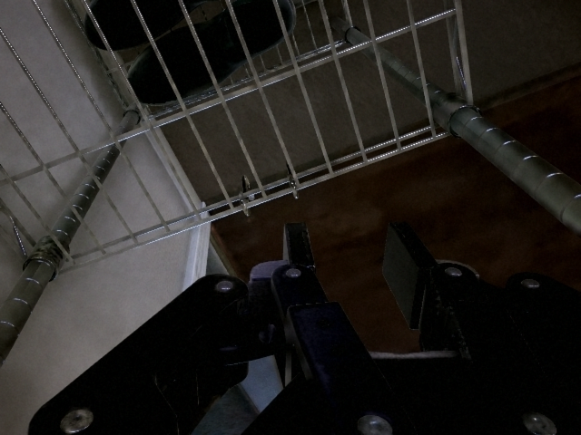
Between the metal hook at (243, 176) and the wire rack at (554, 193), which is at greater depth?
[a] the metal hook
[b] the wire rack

a

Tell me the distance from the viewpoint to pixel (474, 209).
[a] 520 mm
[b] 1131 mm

b

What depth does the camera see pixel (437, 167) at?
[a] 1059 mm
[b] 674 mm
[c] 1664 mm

a

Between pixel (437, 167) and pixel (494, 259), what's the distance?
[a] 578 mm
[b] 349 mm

b

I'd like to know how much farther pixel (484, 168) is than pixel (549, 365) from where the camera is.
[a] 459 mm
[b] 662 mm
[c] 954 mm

c

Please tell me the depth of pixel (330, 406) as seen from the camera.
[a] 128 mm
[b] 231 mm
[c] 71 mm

c

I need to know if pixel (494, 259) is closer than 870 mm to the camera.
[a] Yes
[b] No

b

